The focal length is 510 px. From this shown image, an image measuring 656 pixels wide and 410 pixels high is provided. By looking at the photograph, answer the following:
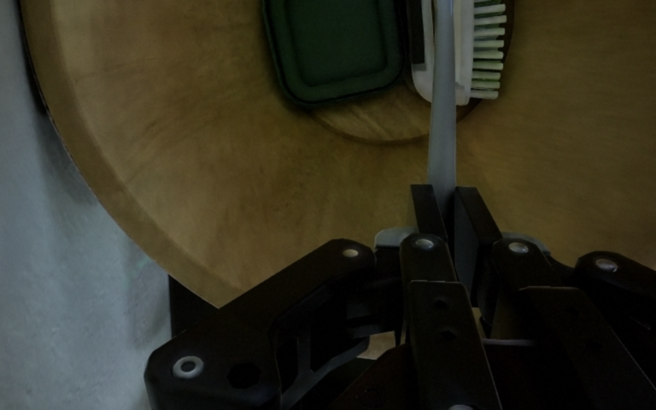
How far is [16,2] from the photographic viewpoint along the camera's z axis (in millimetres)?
202

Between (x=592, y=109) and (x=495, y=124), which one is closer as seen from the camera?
(x=592, y=109)

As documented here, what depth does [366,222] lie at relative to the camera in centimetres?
31.2

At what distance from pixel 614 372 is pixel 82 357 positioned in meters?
0.27

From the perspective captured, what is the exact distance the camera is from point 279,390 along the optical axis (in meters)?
0.08

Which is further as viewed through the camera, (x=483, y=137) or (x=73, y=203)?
(x=483, y=137)

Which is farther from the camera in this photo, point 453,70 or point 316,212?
point 316,212

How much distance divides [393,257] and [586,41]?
0.745ft

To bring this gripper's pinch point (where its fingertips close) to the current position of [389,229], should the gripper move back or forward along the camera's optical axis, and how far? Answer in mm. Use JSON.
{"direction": "back", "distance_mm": 28}

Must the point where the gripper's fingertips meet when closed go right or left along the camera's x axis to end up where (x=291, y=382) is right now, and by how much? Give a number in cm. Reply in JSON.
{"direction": "left", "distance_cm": 4.4}

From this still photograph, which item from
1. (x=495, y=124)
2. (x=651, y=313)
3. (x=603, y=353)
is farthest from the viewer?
(x=495, y=124)

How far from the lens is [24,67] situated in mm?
209

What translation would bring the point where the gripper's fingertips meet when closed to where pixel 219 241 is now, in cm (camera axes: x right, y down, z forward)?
(-9.1, 1.6, 8.9)

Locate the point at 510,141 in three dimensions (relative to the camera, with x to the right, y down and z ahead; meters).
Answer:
(0.112, -0.039, 0.316)

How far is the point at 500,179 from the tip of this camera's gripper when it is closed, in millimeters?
155

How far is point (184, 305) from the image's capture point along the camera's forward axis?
1.376ft

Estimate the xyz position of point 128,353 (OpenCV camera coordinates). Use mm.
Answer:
(-132, 98, 339)

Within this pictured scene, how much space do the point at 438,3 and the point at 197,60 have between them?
161 millimetres

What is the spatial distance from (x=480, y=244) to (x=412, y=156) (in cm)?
21.8

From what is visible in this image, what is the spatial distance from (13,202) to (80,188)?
5.4 cm

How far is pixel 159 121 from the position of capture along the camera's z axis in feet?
0.86

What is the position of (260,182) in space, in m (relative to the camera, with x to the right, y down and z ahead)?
(-0.039, -0.013, 0.302)

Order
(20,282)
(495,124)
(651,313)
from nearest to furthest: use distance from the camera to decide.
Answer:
(651,313), (20,282), (495,124)

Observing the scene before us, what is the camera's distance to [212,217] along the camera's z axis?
265 millimetres

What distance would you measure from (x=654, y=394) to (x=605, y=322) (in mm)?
17

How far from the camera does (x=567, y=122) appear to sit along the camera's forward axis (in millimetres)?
292

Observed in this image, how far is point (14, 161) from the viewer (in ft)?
0.68
